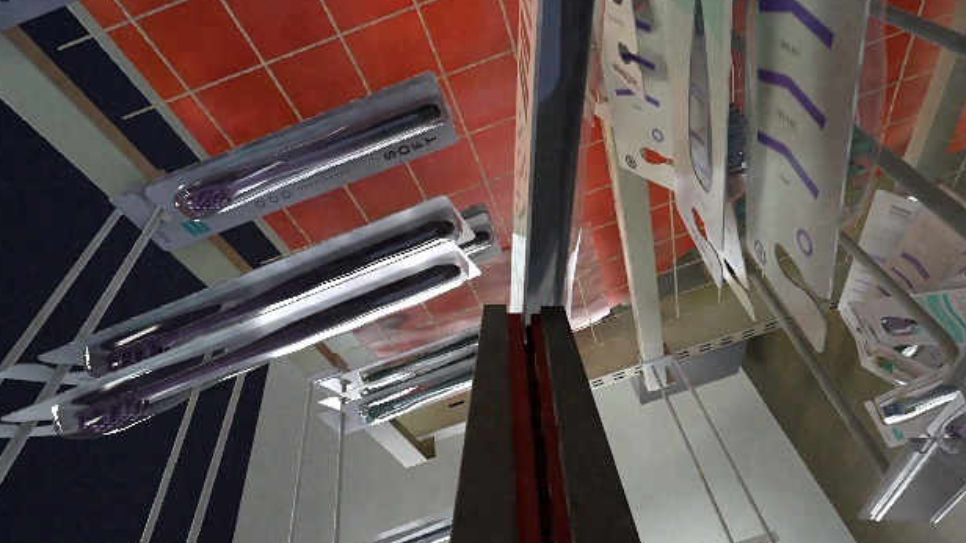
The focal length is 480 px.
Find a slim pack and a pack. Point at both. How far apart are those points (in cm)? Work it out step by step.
Slim pack: pixel (816, 52), depth ≈ 10.8 cm
Pack: pixel (294, 160), depth ≈ 31.5 cm
Difference across the image ≈ 20.4 cm
Depth difference = 31.5 - 10.8 = 20.7 cm
Total distance = √(difference across the image² + depth difference²) = √(20.4² + 20.7²) = 29.1 cm
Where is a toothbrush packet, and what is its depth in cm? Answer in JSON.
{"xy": [559, 19], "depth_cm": 7.0}
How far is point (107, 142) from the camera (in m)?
0.322
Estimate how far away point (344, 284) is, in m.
0.192
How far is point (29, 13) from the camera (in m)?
0.224
